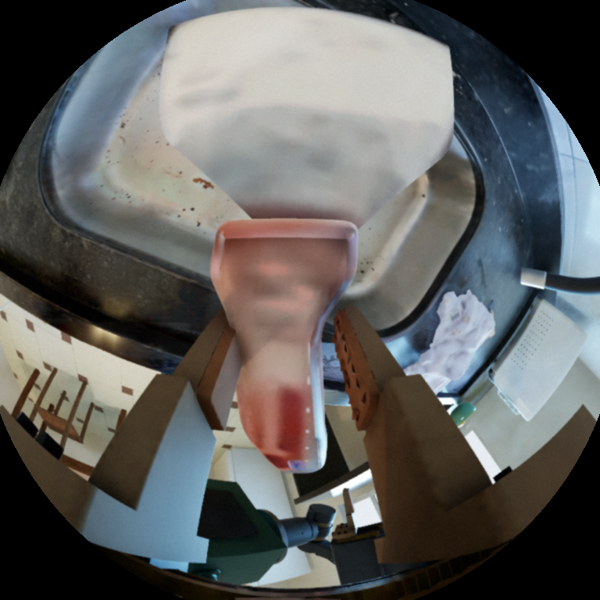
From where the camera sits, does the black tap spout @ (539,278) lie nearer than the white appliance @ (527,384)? yes
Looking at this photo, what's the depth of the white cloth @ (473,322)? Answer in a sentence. Relative to the camera, the white cloth @ (473,322) sits at a depth of 31.5 cm.
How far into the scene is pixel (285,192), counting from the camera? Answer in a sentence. Relative to the camera, pixel (285,192) sits at a depth of 4.9 cm.
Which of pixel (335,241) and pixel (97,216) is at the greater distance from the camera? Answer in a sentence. Between pixel (335,241) and pixel (97,216), the object deeper in the scene is pixel (97,216).
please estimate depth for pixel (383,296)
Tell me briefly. The scene depth at pixel (383,296) is 40.1 cm.
